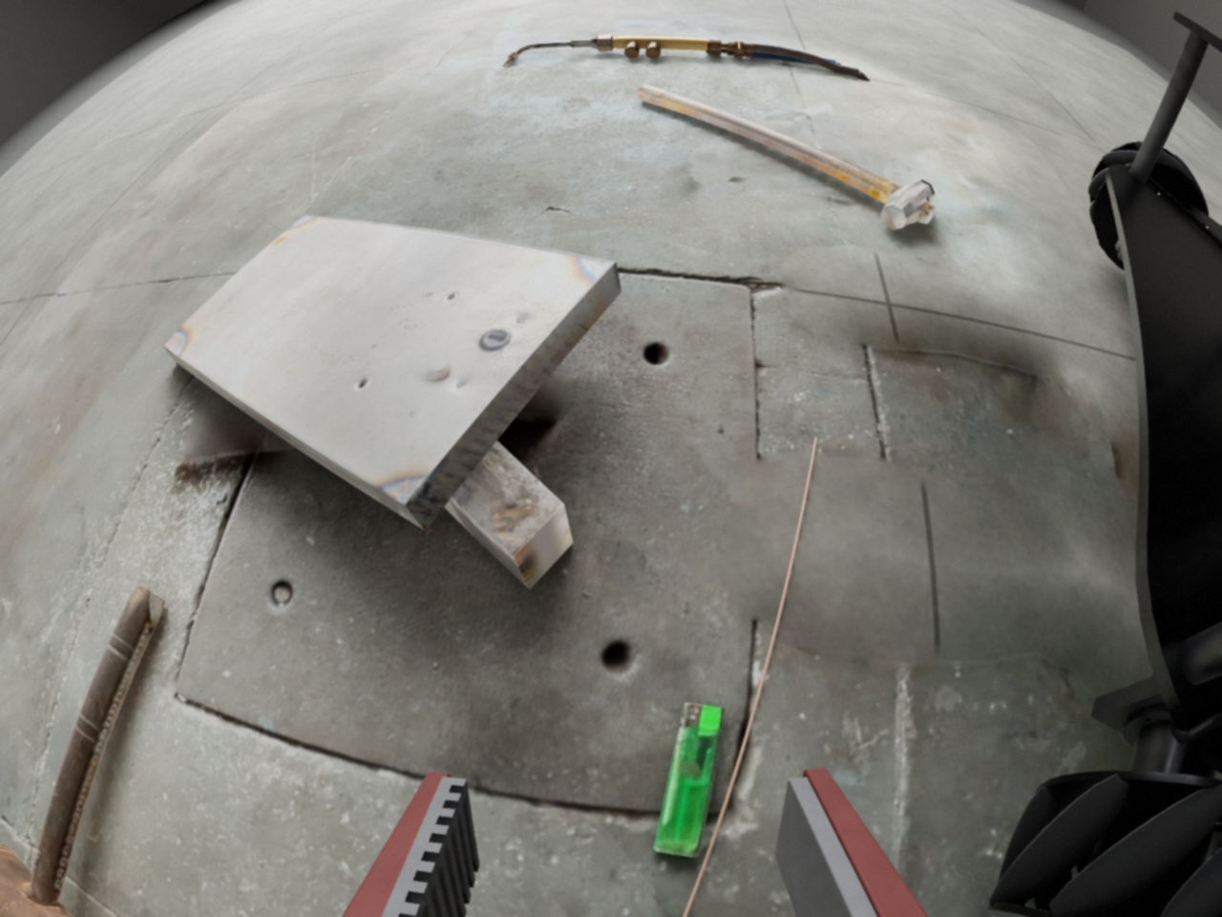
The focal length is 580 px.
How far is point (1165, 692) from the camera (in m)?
0.140
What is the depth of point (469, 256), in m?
0.392
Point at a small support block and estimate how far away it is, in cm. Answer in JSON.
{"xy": [504, 493], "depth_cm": 30.3}
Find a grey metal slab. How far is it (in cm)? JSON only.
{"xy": [348, 376], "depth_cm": 33.5}
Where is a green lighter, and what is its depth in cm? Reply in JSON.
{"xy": [684, 820], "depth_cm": 24.7}
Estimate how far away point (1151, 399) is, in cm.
20.6
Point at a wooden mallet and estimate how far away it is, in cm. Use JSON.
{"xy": [95, 711], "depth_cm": 24.9}
